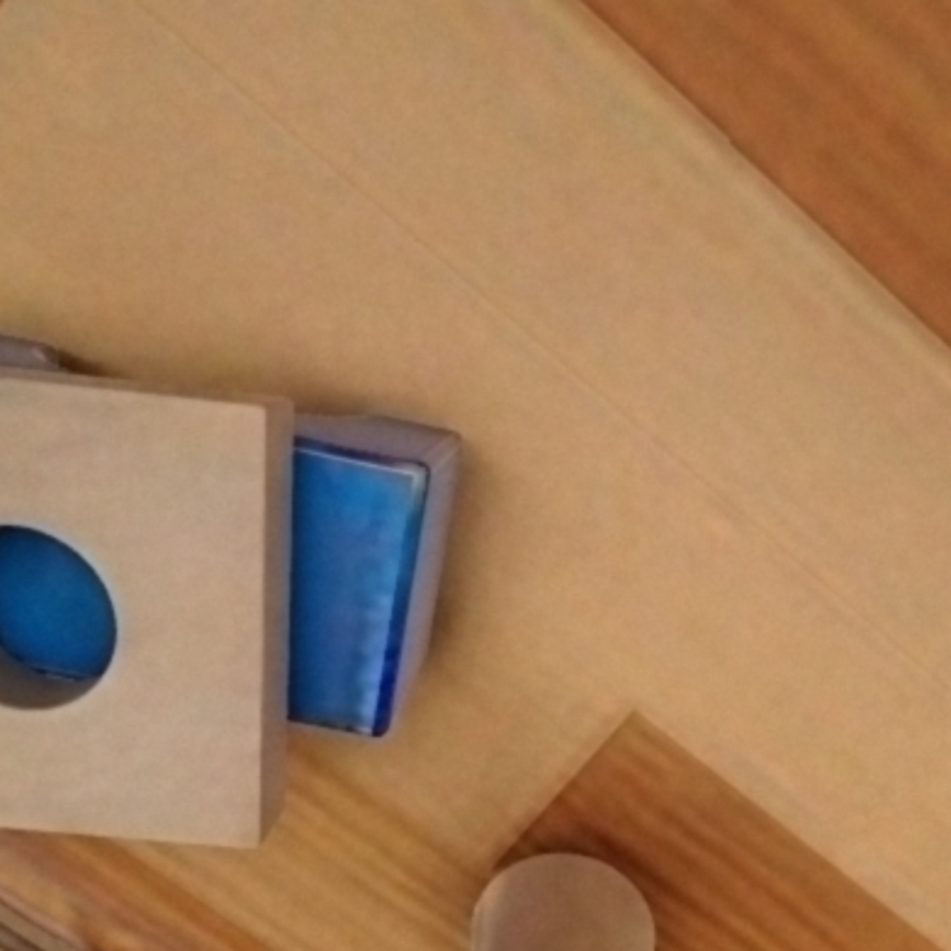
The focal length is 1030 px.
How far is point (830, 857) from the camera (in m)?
0.143
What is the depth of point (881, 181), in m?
0.119
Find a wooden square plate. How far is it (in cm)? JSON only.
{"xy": [91, 446], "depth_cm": 8.9}
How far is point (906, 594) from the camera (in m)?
0.133
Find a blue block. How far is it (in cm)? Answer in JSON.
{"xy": [349, 509], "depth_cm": 10.0}
